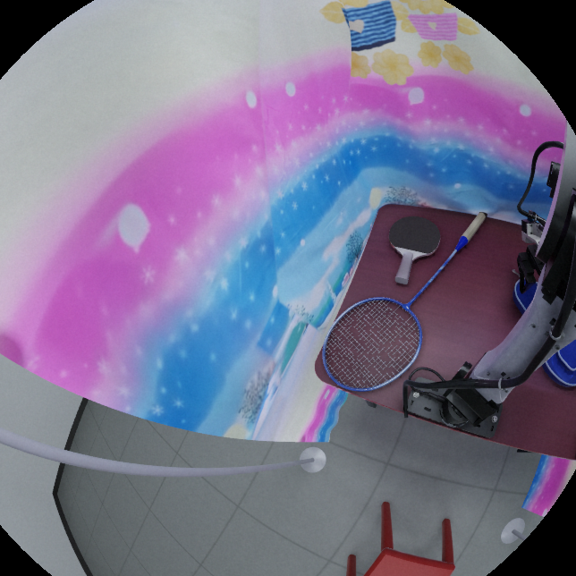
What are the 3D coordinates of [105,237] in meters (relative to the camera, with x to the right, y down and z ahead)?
(-0.169, -0.051, 0.176)

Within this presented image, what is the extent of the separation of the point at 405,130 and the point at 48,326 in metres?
0.719

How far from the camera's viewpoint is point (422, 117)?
397 mm

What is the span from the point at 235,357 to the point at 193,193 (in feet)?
0.792

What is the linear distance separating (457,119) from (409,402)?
0.619 meters

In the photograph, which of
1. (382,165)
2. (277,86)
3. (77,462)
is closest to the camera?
(77,462)

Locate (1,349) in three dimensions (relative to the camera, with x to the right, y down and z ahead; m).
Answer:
(-0.246, 0.048, 0.093)

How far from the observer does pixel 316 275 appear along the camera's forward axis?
0.532 m

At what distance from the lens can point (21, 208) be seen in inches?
3.99

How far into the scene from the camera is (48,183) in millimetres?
118

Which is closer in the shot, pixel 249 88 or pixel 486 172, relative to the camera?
pixel 249 88

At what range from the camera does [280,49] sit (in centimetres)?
27.3

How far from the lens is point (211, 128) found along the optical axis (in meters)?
0.246

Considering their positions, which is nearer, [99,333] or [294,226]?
[99,333]

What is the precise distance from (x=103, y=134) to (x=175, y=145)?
85mm

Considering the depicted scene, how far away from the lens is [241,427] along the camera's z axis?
0.382 metres

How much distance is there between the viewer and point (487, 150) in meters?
0.362
